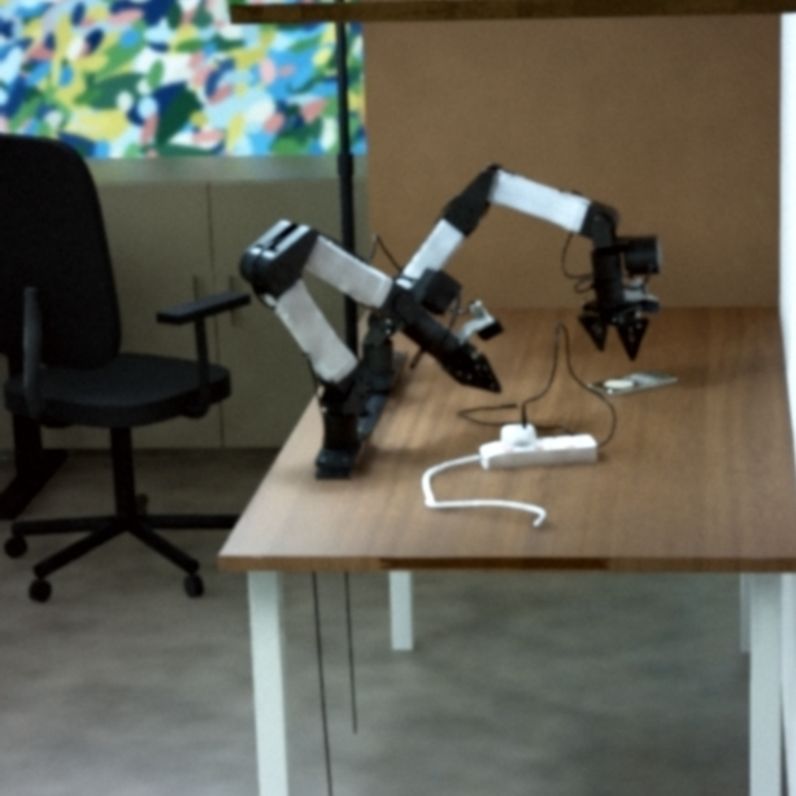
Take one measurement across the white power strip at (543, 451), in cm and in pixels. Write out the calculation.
Actual size ~ 19.1 cm
Endpoints: (482, 456), (595, 448)
Size in pixels = sqrt((595 - 482)**2 + (456 - 448)**2) = 113 px
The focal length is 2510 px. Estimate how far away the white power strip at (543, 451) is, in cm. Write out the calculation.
Depth = focal length * actual size / size in pixels = 2510 * 19.1 / 113 = 424.3 cm
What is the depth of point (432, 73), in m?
5.297
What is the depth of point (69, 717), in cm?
524.0
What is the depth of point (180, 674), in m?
5.461
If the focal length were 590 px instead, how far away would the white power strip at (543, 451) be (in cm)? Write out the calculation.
Depth = focal length * actual size / size in pixels = 590 * 19.1 / 113 = 99.7 cm
